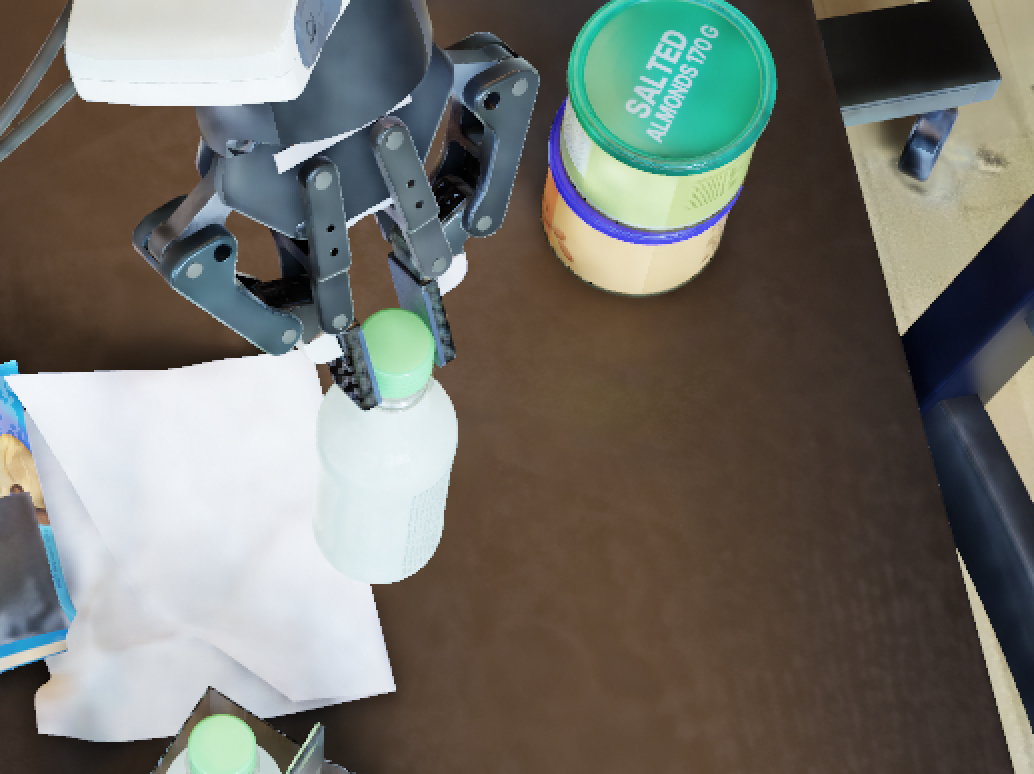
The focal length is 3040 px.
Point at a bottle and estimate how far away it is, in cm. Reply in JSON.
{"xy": [391, 489], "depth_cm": 103.1}
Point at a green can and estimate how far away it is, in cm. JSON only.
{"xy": [635, 205], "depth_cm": 129.9}
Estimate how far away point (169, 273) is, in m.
0.90
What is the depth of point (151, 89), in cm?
80.5
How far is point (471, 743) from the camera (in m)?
1.30
